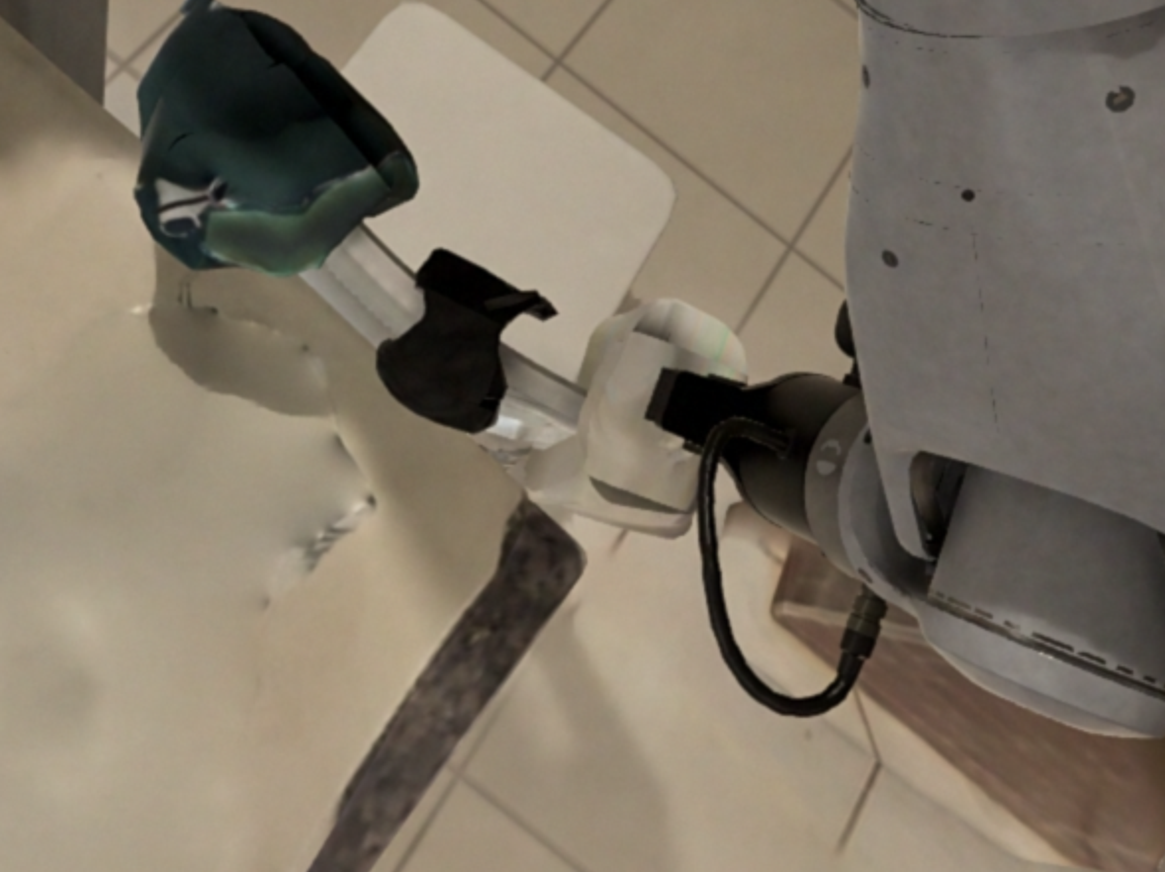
Tell me the distance from the viewpoint to the dark green cloth seen at 252,161. In cm, please. Round it.

67

Hey, how wide's the dark green cloth seen at 252,161? In cm, please. Round it.

15

What depth would a depth sensor at the camera report for the black cloth seen at 418,368? In cm, please. Round it.

69

